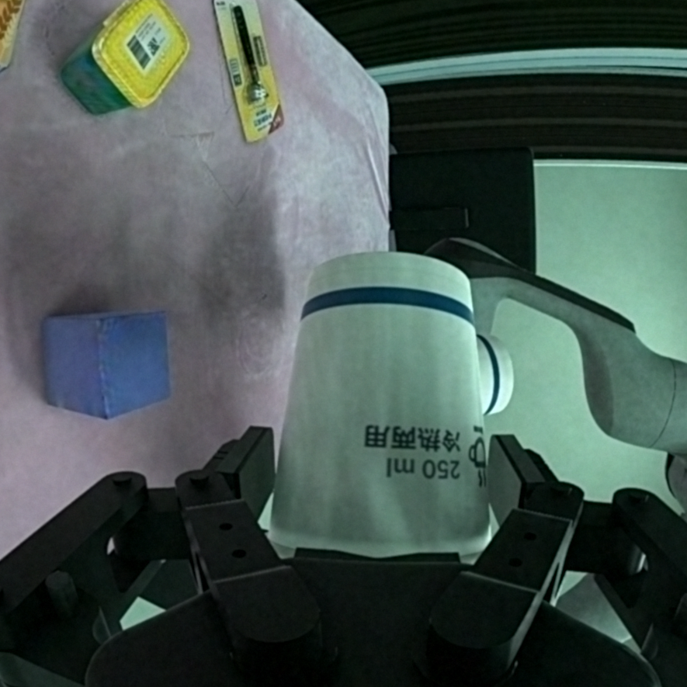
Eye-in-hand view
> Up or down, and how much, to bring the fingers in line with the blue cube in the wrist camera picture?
up by 0.5 cm
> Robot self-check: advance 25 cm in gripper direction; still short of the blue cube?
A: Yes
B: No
B
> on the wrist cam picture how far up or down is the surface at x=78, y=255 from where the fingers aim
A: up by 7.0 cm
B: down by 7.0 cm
A
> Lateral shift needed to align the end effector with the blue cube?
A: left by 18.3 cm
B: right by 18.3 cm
A
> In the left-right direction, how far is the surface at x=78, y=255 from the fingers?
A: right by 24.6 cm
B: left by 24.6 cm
B
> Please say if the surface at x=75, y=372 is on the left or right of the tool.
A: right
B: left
B
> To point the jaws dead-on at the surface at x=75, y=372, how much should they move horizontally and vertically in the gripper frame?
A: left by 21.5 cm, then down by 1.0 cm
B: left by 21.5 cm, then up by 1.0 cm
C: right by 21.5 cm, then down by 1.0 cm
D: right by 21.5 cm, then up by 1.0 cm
A
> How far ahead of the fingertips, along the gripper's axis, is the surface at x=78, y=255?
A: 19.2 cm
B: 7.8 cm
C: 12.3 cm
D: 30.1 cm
A
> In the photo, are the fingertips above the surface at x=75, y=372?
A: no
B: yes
A
